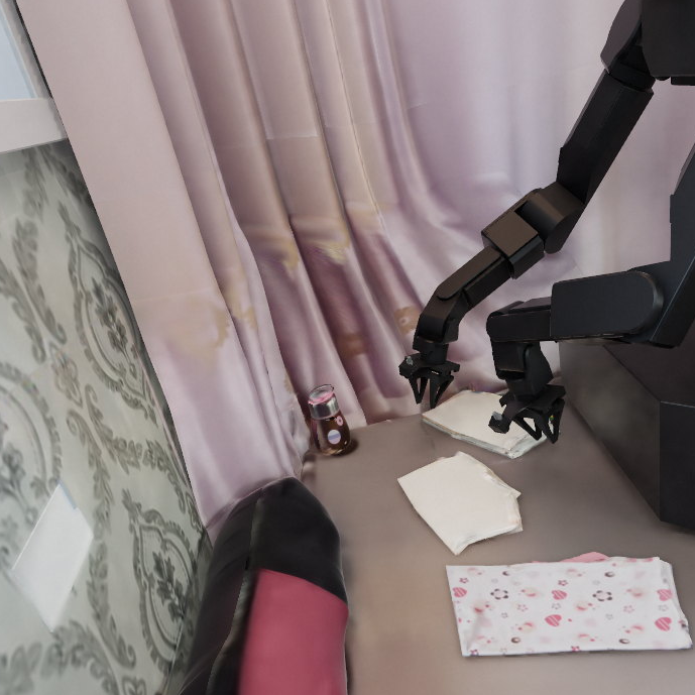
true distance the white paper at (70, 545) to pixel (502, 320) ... 703 millimeters
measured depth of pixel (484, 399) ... 1465 millimeters
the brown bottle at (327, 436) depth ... 1412 millimeters
